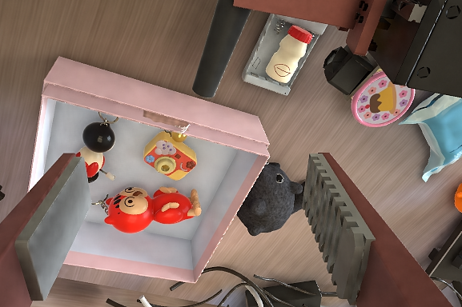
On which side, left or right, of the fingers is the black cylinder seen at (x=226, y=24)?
Right.
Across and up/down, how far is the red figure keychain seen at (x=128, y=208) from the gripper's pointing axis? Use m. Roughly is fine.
0.08 m left, 0.16 m down.
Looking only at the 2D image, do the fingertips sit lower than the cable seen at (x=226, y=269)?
No.
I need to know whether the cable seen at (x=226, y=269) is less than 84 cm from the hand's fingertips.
Yes.
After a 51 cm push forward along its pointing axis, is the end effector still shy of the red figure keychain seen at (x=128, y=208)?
No.
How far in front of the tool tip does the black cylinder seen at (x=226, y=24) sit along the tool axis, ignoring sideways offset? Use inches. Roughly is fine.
5 in.
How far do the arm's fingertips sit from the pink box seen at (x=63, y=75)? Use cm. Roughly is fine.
22 cm.
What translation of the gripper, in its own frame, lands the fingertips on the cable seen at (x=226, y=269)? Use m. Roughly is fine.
0.03 m right, 0.32 m down, 0.28 m forward.
